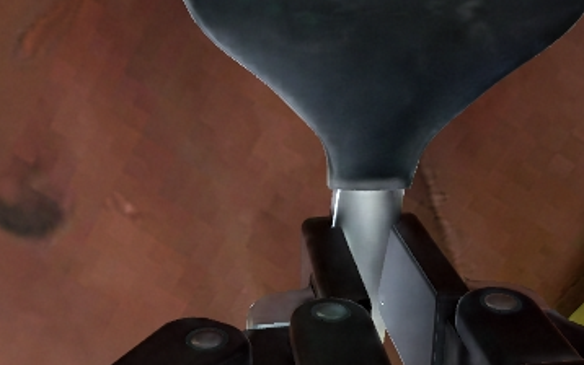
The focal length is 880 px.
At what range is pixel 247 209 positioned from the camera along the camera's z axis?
0.749 feet

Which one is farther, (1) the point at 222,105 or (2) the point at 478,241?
(2) the point at 478,241

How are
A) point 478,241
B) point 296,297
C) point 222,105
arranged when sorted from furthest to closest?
point 478,241
point 222,105
point 296,297

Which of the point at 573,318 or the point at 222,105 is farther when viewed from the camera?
the point at 573,318

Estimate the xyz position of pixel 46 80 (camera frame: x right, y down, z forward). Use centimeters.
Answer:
(-5.9, -2.5, 21.1)

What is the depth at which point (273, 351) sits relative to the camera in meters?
0.128

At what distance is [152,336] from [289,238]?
0.114m

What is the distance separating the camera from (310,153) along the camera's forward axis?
0.225 meters

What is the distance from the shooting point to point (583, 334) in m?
0.132

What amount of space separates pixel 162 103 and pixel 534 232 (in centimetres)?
10.5

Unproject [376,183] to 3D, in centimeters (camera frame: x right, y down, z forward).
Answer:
(1.4, 0.0, 15.4)

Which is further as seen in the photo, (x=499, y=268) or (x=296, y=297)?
(x=499, y=268)

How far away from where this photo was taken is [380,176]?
0.153 m

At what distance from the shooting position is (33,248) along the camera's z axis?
225mm

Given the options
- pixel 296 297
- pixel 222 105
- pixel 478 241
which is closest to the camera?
pixel 296 297

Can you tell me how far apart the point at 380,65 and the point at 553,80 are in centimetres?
10.2

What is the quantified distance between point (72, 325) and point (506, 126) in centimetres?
12.5

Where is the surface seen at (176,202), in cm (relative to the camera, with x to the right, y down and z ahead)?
(-3.0, 0.5, 22.5)

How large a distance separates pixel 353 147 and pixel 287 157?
0.077 m

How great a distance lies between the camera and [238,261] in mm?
233

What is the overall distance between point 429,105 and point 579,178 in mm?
107

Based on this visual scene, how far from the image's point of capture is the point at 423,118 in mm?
145

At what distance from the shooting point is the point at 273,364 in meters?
0.125
